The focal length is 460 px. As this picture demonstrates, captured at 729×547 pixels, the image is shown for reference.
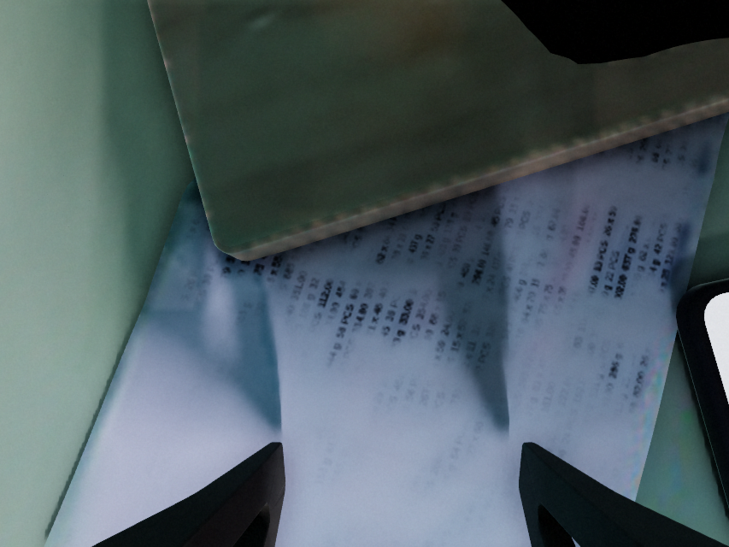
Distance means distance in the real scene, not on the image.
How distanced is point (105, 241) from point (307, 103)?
0.244 feet

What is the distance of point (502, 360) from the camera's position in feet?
0.42

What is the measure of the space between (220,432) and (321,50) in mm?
109

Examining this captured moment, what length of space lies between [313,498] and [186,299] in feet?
0.22

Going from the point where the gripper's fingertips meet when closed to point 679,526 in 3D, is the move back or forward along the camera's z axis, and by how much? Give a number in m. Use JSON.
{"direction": "back", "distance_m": 0.050}

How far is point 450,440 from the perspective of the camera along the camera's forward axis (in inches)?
4.96

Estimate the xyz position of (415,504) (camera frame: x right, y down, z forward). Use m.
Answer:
(0.014, 0.064, 0.125)

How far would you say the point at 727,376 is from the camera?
0.383 feet

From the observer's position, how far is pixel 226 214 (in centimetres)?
12.1

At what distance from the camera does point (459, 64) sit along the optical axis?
12.3 centimetres

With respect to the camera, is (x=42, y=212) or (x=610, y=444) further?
(x=42, y=212)

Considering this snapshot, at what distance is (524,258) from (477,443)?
0.178 ft

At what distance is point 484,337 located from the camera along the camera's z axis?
129mm

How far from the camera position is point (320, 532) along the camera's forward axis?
0.411 feet

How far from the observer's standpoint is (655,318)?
0.13m

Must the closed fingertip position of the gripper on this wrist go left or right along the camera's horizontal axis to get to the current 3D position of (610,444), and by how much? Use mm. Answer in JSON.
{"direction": "right", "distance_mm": 59}

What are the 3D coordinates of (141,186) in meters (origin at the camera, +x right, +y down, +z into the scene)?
(-0.068, -0.026, 0.144)

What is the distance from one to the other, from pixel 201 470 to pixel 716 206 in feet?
0.56

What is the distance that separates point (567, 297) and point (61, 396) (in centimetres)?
14.9

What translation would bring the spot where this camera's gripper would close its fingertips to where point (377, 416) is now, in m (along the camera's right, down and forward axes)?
(-0.006, -0.008, 0.012)

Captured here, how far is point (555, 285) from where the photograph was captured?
13.0 cm

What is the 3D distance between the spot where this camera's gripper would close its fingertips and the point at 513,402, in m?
0.04

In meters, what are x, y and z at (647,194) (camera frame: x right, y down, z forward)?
(0.085, -0.024, 0.131)
